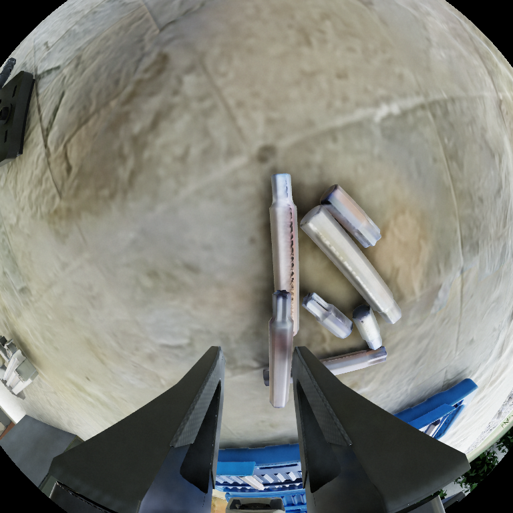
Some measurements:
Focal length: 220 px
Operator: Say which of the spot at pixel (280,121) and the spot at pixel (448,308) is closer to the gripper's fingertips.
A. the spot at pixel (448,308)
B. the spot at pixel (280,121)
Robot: B. the spot at pixel (280,121)
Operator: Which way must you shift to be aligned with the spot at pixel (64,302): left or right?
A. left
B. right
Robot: A. left
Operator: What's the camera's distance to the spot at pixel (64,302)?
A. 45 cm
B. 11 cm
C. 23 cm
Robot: B. 11 cm
